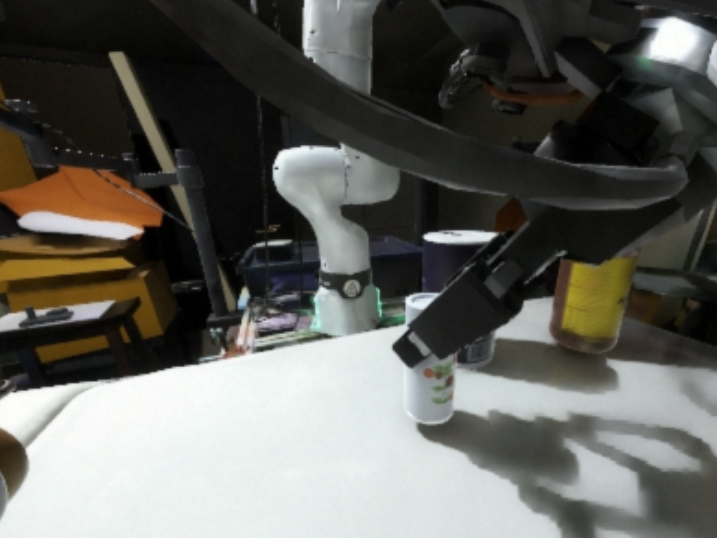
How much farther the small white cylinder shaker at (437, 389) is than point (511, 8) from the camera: 4 inches.
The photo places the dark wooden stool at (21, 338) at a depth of 42 inches.
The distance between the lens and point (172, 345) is 68 inches.
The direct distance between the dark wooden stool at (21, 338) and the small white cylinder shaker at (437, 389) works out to 58 inches.
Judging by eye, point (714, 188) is 4 inches from the camera.
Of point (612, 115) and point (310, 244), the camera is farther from point (310, 244).
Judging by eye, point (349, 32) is 18 inches from the camera.
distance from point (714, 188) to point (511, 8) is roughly 4 inches
